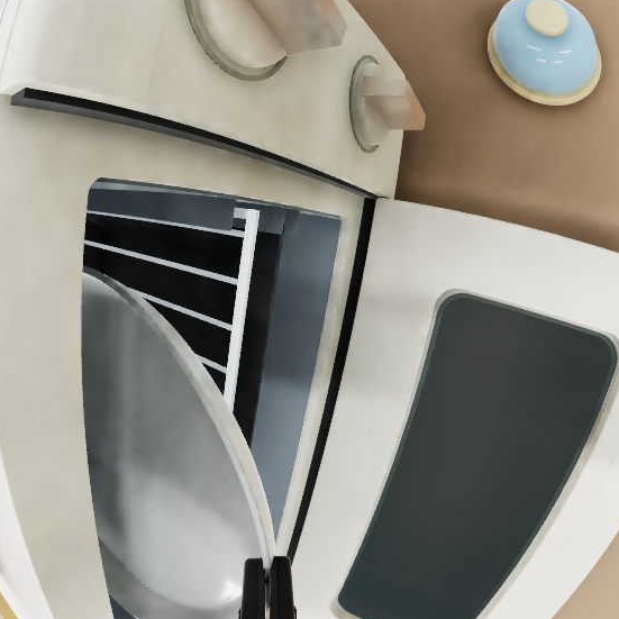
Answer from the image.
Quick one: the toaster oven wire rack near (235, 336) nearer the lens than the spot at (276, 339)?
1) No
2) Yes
2) Yes
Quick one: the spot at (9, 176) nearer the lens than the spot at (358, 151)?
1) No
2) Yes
2) Yes
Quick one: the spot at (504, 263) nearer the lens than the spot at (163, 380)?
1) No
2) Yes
1) No
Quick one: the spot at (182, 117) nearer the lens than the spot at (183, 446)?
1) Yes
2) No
1) Yes
